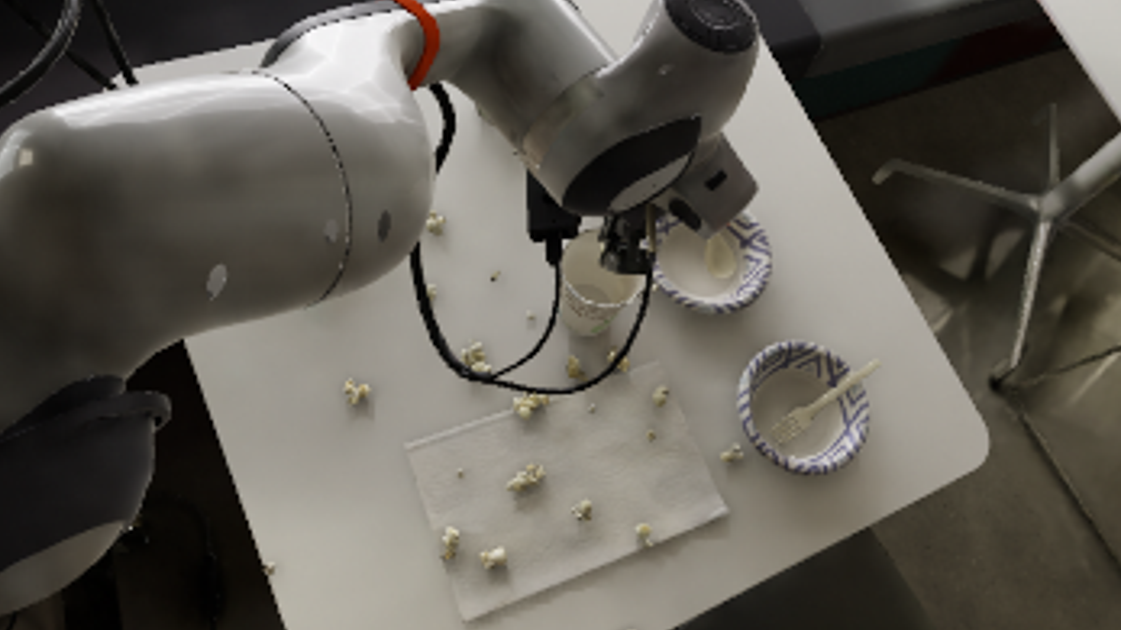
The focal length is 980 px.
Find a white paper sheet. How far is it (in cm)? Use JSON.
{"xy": [599, 463], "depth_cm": 100.1}
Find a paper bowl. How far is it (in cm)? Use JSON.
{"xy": [838, 434], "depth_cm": 108.2}
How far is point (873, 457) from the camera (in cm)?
109.4
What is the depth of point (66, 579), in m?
0.382
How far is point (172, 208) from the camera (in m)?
0.363
